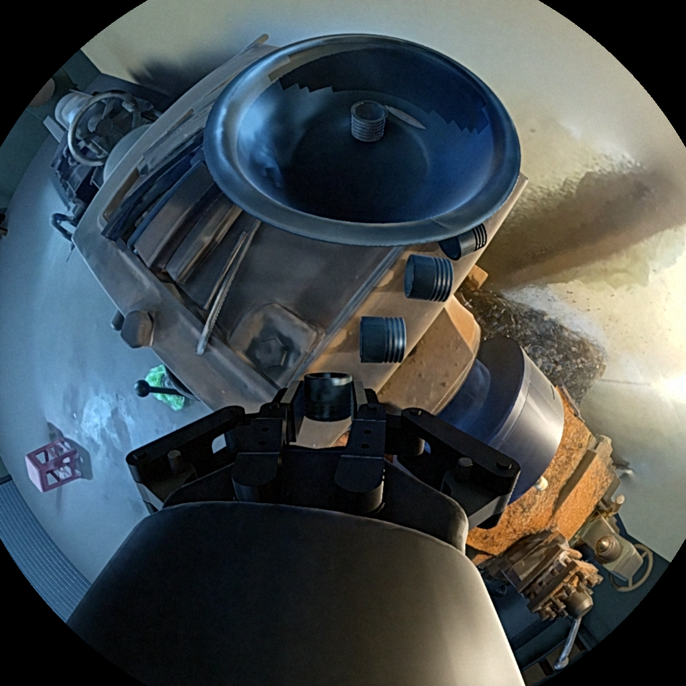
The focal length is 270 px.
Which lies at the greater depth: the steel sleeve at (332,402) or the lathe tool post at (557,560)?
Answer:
the lathe tool post
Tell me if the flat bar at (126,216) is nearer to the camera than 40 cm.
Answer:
yep
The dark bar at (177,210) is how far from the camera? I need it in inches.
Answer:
6.1 in
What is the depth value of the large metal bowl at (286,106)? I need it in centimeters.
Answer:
16.1 cm
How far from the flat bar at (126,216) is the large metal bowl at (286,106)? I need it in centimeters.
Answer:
16.6 cm
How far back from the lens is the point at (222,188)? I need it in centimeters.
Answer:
11.8 cm
